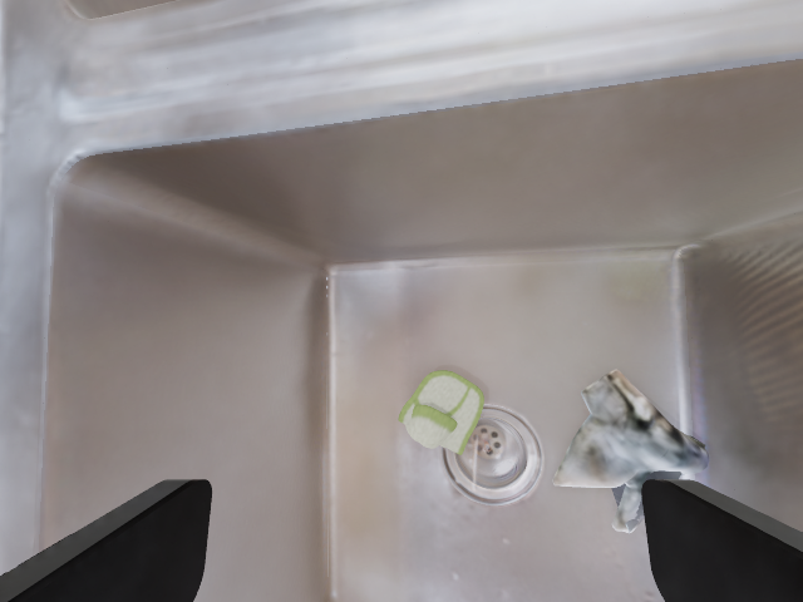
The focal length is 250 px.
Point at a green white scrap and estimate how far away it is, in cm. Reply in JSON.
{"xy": [448, 417], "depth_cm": 28.2}
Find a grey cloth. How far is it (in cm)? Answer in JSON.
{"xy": [617, 418], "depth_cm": 26.4}
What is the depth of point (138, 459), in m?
0.12
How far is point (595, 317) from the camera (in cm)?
28.1
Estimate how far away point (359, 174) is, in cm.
11.5
